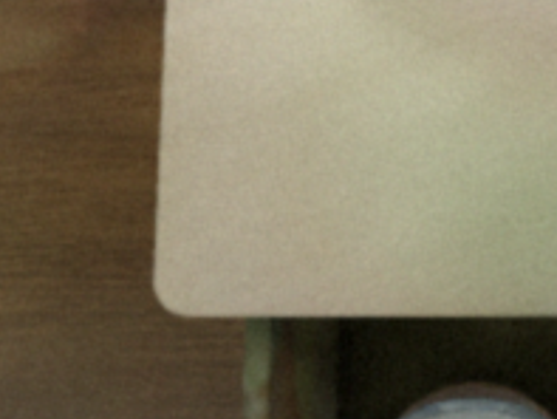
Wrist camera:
In this image, is the spot at (524,341) over 10 cm away from the camera? (Y/N) Answer: Y
Find out if the spot at (216,43) is farther than 12 cm from the camera
(Y/N) Answer: Y
How far do you reckon the spot at (320,1) is from the spot at (524,341) (cm)? Answer: Estimated: 13.2 cm.
